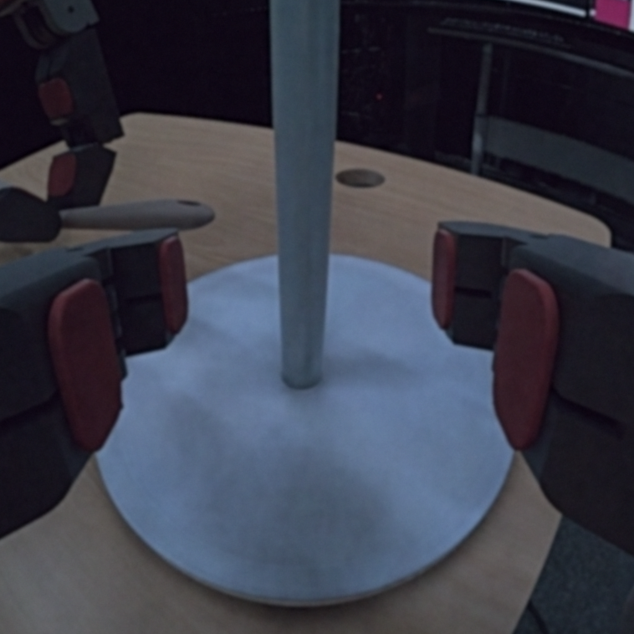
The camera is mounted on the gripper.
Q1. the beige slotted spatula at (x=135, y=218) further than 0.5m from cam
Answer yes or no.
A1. No.

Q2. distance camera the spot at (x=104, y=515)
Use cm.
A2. Depth: 15cm.

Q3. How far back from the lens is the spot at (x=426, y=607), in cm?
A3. Roughly 13cm from the viewpoint.

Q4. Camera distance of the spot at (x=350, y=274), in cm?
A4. It's about 26cm away.

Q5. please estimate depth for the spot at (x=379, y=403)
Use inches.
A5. Roughly 7in.

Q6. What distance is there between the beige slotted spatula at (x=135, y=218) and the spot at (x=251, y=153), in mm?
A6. It comes to 292mm.

